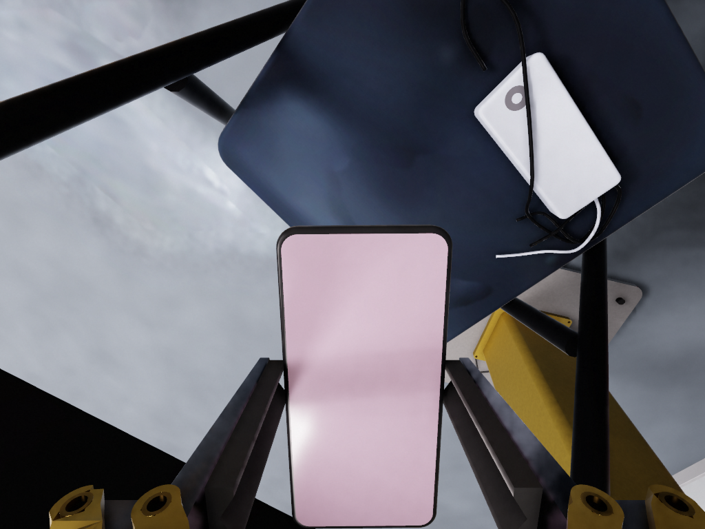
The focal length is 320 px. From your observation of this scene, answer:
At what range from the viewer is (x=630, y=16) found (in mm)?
282

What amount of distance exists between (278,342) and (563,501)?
105.1cm

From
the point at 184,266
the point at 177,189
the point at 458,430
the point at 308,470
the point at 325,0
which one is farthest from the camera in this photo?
the point at 184,266

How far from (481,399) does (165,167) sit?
0.970 m

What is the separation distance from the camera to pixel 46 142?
87.6 centimetres

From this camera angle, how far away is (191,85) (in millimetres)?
283

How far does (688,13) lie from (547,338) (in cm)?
71.0

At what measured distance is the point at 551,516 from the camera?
0.081m

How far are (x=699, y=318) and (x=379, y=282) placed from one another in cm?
113.1

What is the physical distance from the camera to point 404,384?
0.147 metres

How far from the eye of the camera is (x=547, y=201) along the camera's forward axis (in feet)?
1.090

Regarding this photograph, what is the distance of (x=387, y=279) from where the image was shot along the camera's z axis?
0.136 metres

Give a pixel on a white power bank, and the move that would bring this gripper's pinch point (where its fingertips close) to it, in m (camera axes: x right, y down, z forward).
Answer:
[559, 183], offset (0.202, -0.133, 0.161)

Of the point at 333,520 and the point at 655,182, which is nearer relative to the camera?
the point at 333,520

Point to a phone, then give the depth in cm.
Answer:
(351, 363), 14.4 cm

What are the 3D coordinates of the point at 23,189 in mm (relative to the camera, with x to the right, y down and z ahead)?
(-972, -221, 952)

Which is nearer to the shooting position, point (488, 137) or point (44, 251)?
point (488, 137)

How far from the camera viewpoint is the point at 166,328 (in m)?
1.111

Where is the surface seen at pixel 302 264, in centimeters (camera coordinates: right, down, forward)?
(-2.1, 0.0, 13.4)
